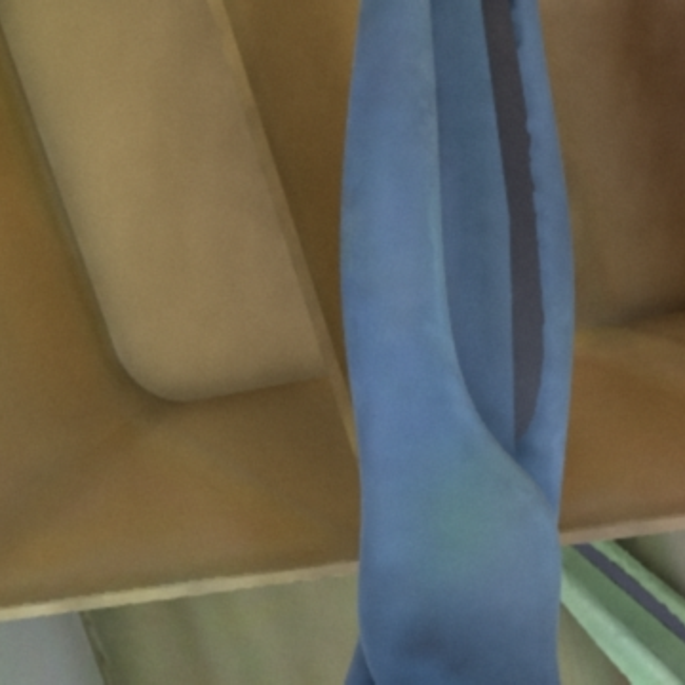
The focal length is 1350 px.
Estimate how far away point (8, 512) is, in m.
0.22
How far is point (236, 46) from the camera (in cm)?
15.5
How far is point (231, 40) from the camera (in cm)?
15.5
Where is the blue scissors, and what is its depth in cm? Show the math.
Pixel: (478, 335)
Edges: (344, 342), (572, 342)
Apparent span = 572 − 344 = 228 px
Actual span ≈ 1.9 cm
Depth = focal length × actual span / apparent span = 1350 × 1.9 / 228 = 11.2 cm
